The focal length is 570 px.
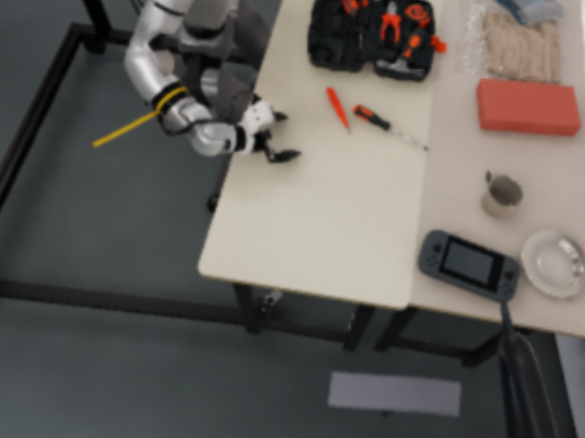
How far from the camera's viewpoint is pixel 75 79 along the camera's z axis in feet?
7.143

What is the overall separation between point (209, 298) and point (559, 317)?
111.3 cm

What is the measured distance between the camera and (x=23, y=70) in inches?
86.28

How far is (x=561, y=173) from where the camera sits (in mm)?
1152

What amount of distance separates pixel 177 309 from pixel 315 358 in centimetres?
43.0

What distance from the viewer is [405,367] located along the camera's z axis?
176.4cm

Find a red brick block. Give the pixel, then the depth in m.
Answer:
(497,111), 1.160 m

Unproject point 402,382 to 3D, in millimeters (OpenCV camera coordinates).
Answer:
(209, 301, 1075)

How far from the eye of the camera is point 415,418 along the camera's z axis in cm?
170.9

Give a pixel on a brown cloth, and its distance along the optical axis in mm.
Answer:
(539, 49), 1255 mm

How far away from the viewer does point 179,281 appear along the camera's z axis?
6.163ft

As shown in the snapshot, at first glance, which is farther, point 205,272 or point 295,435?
point 295,435

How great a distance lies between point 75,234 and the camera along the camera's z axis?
194.2cm

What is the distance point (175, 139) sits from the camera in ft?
6.821

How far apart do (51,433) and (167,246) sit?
569mm

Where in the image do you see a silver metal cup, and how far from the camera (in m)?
(507, 197), 1.126 m

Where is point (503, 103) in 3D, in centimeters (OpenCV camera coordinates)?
(46.4, -25.1, 116.8)

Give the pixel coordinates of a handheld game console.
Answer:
(458, 264)

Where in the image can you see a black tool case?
(338, 38)

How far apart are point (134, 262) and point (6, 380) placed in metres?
0.432

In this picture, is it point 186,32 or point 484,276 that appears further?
point 186,32

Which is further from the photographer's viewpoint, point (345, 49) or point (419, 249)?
point (345, 49)
